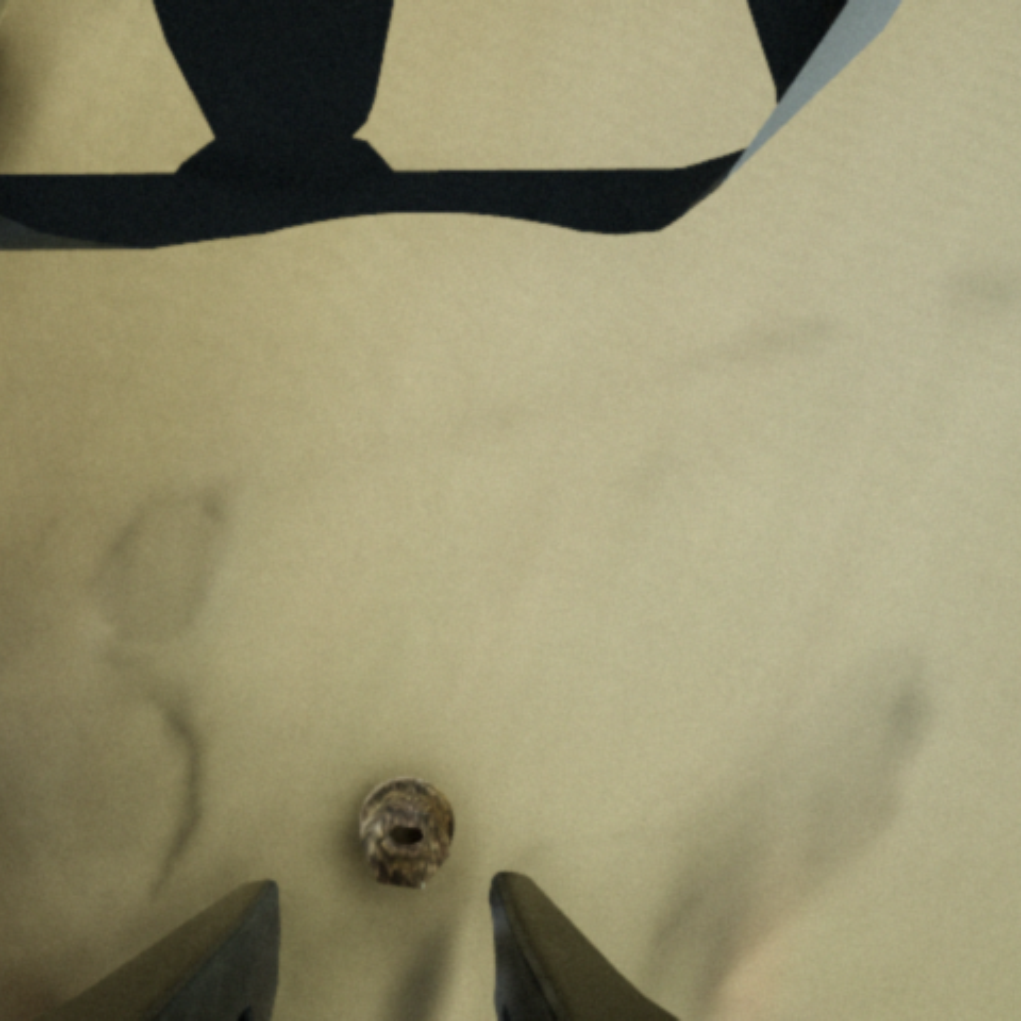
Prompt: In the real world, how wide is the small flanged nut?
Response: 1.5 centimeters

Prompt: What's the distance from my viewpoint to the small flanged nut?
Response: 9.5 centimeters

